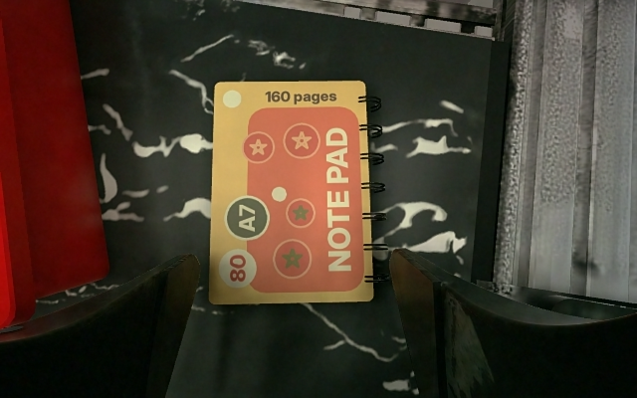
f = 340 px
How much distance separates the camera from the spot at pixel [116, 231]?
A: 169 millimeters B: 686 millimeters C: 340 millimeters
A

Let me know the depth of the spot at pixel [154, 197].
A: 119 millimeters B: 171 millimeters C: 246 millimeters D: 354 millimeters
B

Is the spiral notepad at [286, 208] less than 330 millimeters from the camera?
A: No B: Yes
B

Please tell me the depth of the spot at pixel [468, 108] as seen from the camera.
A: 321 millimeters B: 181 millimeters
B

